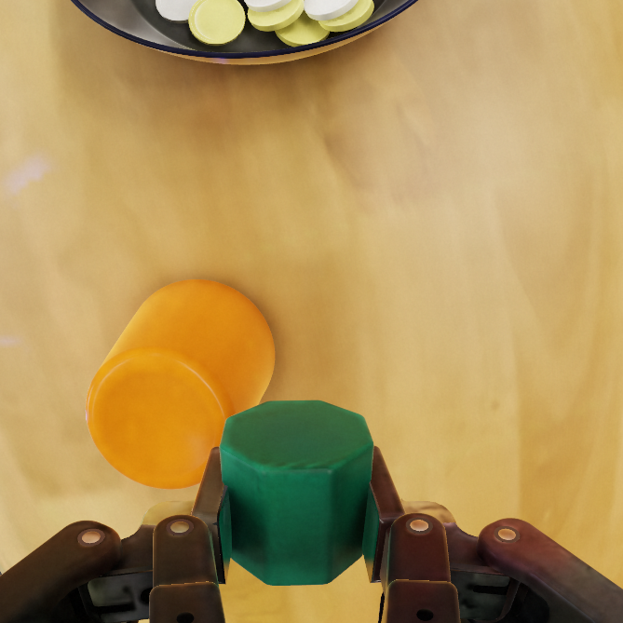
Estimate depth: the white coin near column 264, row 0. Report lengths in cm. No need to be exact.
19 cm
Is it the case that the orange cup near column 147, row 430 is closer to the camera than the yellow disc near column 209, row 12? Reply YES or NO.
YES
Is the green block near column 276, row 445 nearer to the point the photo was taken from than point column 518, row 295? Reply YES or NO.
YES
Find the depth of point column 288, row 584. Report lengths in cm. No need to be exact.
11 cm
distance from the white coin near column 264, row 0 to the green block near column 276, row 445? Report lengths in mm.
189 mm
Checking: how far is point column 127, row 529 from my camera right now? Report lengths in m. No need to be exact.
0.26 m
